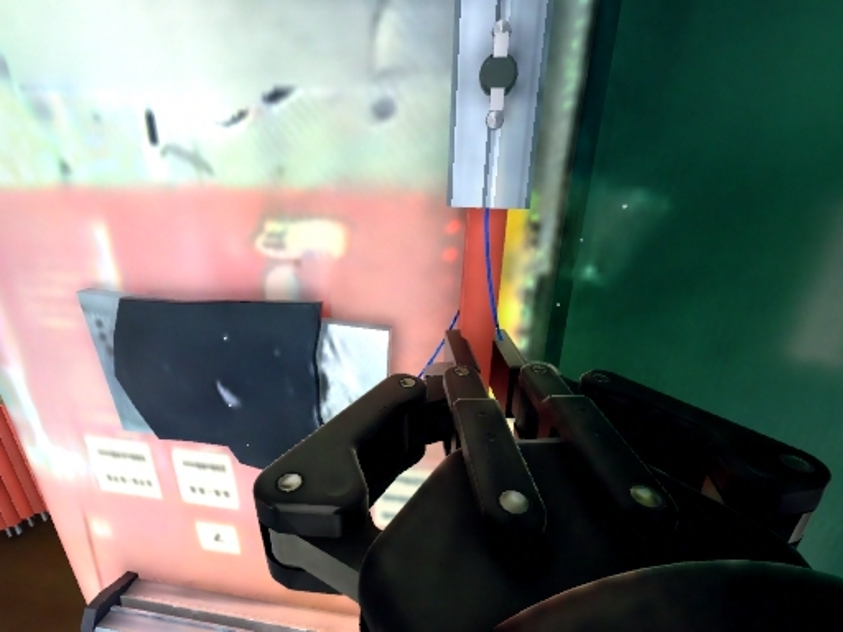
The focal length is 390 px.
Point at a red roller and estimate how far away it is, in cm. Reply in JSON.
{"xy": [5, 497], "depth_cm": 53.5}
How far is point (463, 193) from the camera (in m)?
0.134
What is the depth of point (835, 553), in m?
0.215
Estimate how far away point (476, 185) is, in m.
0.133
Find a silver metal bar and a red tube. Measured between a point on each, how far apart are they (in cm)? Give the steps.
Silver metal bar: pixel (486, 104), depth ≈ 12.4 cm
Red tube: pixel (473, 316), depth ≈ 15.5 cm
Difference across the image ≈ 6.8 cm
Depth difference = 15.5 − 12.4 = 3.1 cm
Total distance = √(difference across the image² + depth difference²) = √(6.8² + 3.1²) = 7.5 cm
